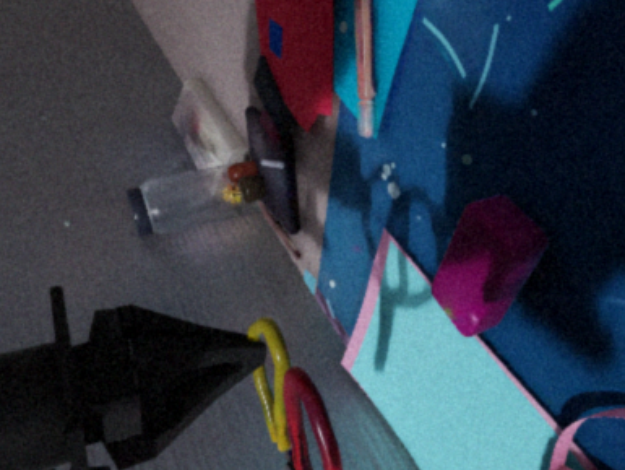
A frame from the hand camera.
Checking: how far is the magenta block at column 492, row 233 from my camera right now? Report lengths in mm.
Answer:
253
Checking: how far is the red paper at column 306, row 4 from my camera right now? Report lengths in mm.
Answer:
427
Checking: how far is the white box at column 192, row 119 from my camera right now? Report lengths in mm.
Answer:
809
Checking: how far is the surface at column 101, row 59 from my camera right now? Report lengths in mm.
Answer:
1065
Checking: how far is the scissors at column 294, row 381 from my camera right now? Report lengths in mm.
Answer:
207
